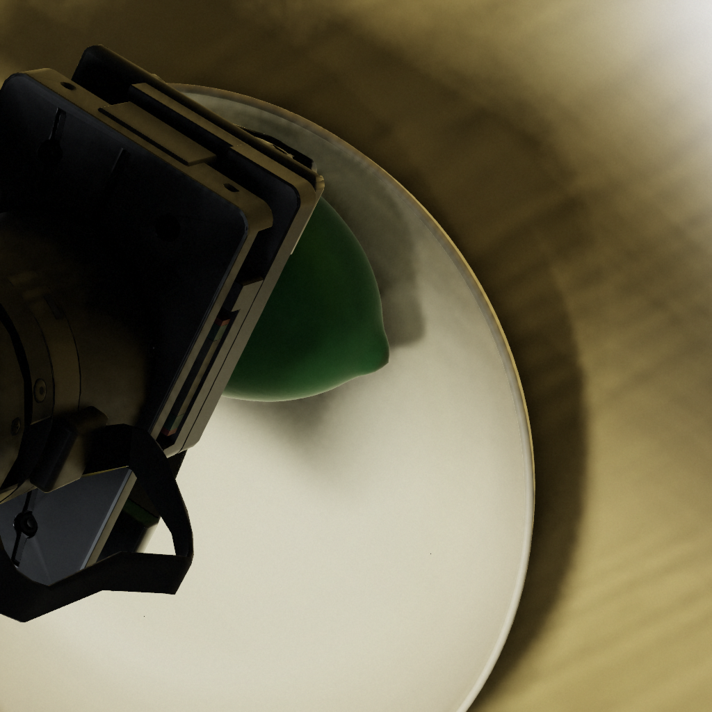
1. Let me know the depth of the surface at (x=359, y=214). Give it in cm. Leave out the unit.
69.3
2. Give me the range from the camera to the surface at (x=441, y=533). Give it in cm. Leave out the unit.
70.3
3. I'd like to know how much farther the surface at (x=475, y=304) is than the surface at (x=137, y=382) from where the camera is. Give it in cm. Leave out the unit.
9.4
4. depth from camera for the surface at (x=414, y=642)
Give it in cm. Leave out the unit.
70.8
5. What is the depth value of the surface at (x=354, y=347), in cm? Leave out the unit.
66.8
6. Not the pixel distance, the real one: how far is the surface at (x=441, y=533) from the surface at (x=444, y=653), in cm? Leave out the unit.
3.0
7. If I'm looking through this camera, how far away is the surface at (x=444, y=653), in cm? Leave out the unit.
70.0
